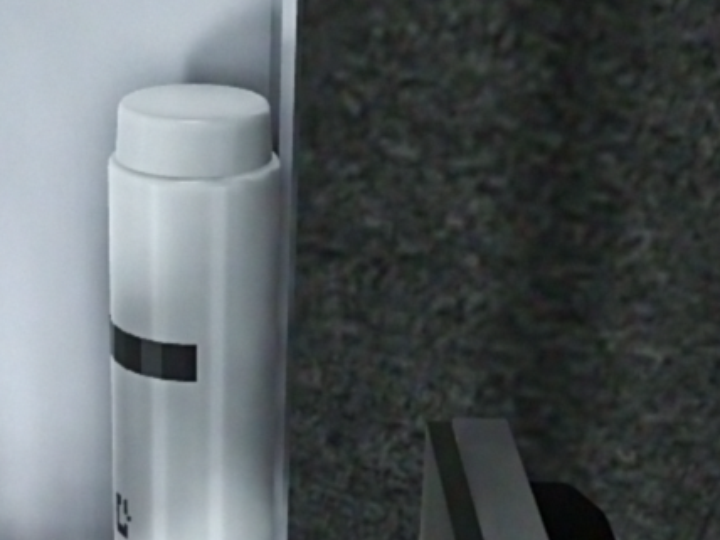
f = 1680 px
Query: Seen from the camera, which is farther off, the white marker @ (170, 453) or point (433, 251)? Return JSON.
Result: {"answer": "point (433, 251)"}
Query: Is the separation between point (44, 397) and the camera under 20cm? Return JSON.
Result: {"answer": true}
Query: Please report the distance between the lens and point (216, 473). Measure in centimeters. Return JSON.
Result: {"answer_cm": 14.9}
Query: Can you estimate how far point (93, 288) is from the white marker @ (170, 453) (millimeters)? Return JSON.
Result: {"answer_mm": 21}
